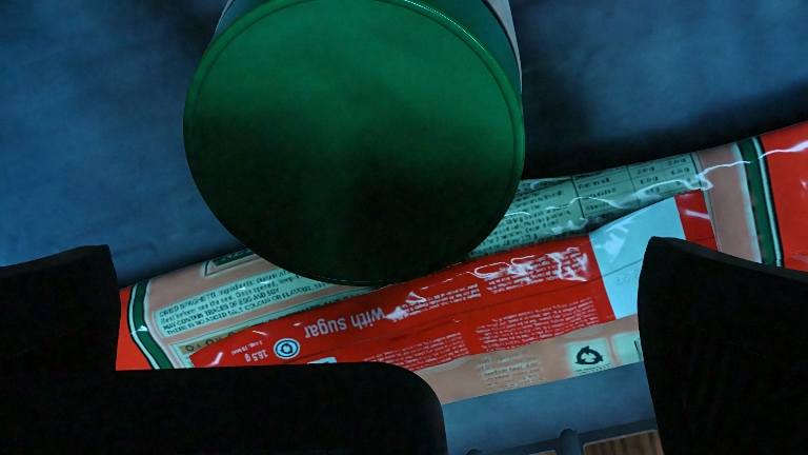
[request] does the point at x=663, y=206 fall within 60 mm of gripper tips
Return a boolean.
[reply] False
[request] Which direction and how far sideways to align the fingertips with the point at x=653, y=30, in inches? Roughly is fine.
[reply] About 3 in right.
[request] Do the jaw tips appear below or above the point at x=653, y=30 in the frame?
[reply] The jaw tips appear below the point at x=653, y=30 in the frame.
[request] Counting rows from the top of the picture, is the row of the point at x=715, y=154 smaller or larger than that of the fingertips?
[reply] The row number is smaller for the point at x=715, y=154.
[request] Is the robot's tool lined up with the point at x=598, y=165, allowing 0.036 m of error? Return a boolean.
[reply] False
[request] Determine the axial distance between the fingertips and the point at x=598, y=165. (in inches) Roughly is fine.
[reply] The point at x=598, y=165 is 4 in ahead.
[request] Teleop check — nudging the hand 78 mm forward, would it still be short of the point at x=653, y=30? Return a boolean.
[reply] True
